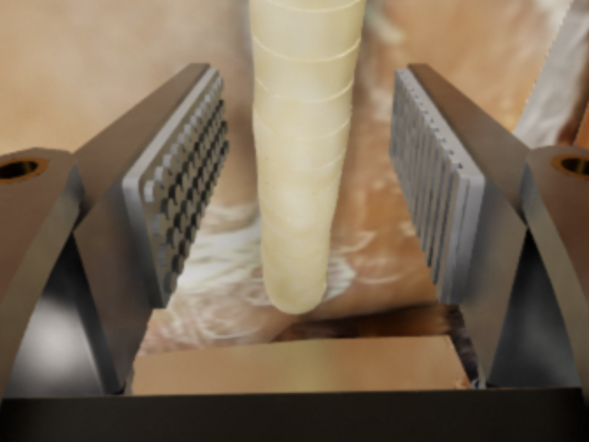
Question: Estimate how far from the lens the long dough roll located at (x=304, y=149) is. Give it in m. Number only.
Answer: 0.110

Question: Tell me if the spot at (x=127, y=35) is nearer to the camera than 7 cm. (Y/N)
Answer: N

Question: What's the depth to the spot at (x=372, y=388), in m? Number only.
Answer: 0.176

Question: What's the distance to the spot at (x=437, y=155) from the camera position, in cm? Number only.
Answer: 6.8

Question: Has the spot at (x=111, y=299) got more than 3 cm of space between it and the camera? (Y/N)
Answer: Y

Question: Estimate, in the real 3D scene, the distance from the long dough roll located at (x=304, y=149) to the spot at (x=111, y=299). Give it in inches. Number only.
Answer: 2.5

